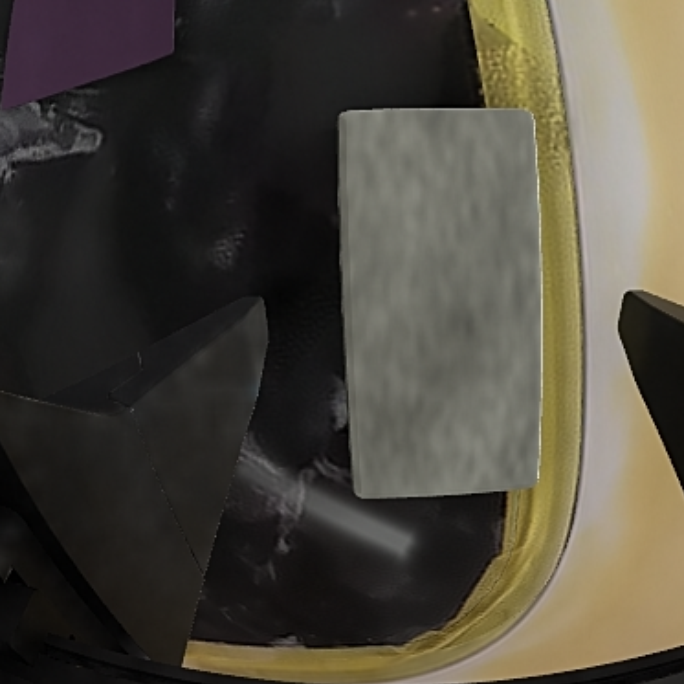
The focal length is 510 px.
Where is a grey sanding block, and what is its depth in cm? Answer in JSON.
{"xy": [402, 224], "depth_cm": 12.7}
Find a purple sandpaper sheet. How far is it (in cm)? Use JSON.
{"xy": [105, 10], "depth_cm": 13.8}
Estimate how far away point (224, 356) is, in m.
0.083
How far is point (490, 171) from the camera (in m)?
0.127
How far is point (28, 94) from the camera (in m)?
0.139
